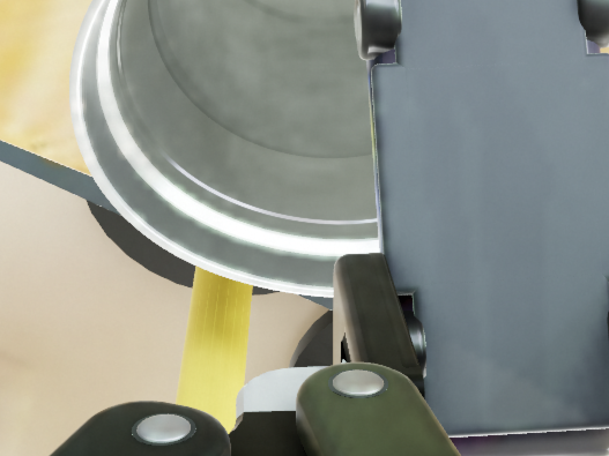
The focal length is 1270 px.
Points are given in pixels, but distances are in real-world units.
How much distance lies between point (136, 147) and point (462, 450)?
0.395ft

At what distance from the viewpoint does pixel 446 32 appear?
164mm

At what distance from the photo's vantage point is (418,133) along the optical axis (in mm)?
162

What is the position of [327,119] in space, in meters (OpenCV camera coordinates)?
(0.006, -0.026, 0.304)

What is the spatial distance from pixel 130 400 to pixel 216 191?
1.528 meters

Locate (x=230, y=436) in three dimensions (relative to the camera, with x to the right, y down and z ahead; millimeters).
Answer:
(-7, 20, 125)

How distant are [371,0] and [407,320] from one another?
0.041m

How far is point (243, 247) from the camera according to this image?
0.867 feet

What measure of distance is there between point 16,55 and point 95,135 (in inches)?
5.35

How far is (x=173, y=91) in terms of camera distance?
10.97 inches

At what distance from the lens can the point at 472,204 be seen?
16.1cm

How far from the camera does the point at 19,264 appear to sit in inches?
64.17

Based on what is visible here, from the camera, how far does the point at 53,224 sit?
1592mm

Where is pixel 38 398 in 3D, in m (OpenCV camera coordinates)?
(-0.368, 0.237, 1.764)

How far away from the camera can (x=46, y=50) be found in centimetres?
36.9

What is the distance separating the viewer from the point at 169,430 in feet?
0.374

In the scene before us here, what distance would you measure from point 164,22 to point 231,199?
4.4cm
